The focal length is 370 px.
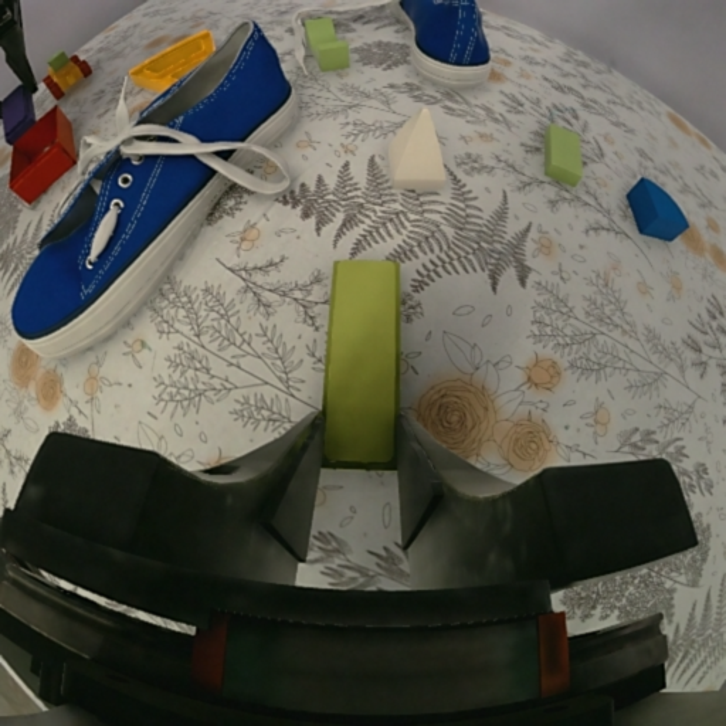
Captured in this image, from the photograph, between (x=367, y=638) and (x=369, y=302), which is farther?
(x=369, y=302)

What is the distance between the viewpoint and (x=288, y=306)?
18.9 centimetres

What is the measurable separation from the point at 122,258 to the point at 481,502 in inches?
8.09

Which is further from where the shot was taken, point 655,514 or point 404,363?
point 404,363

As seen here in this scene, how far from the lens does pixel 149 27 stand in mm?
298

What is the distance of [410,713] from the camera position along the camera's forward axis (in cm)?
1.8

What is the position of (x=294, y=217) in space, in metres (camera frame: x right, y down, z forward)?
(-0.041, -0.086, 0.203)

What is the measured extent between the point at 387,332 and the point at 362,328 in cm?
1.1

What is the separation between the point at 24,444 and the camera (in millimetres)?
171

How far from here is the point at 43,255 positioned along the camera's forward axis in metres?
0.156

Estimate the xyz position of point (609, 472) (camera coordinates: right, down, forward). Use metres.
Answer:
(0.027, 0.012, 0.033)

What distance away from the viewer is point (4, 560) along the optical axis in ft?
0.490

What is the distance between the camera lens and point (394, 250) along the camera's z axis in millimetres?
197

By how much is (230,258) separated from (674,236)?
0.312 m

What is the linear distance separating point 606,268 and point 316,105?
0.237 metres

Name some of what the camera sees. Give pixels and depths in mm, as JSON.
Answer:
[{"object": "red open box", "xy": [37, 172], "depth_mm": 198}, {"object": "yellow-green rectangular block", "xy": [370, 428], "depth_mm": 139}, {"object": "white block", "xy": [424, 166], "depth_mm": 189}, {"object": "green block", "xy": [567, 168], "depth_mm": 198}, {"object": "blue shoe", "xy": [81, 294], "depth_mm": 158}]

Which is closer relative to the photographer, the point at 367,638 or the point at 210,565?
the point at 367,638

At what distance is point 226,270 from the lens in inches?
7.69
